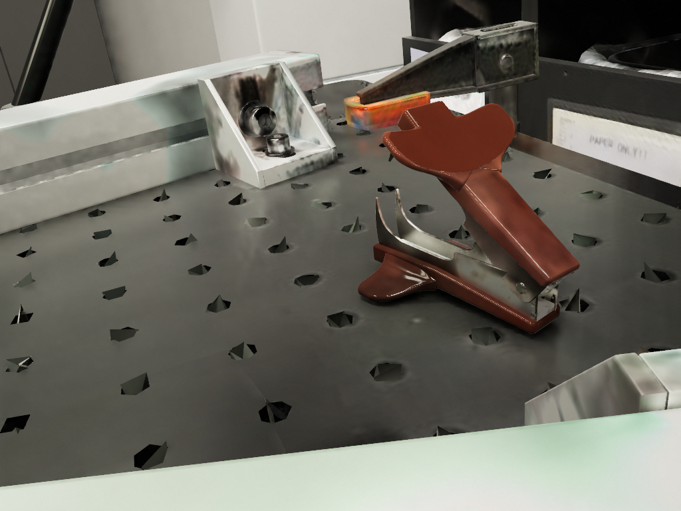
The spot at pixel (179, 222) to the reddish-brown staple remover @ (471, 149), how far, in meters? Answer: 0.124 metres
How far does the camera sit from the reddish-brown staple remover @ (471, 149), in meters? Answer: 0.152 metres
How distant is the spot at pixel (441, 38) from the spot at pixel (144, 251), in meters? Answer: 1.174 metres
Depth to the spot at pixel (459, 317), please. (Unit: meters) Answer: 0.158 metres
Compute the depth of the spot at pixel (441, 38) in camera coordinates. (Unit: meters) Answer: 1.278 metres
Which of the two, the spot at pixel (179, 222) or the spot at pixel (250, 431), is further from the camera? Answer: The spot at pixel (179, 222)
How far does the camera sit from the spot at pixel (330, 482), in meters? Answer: 0.063 metres
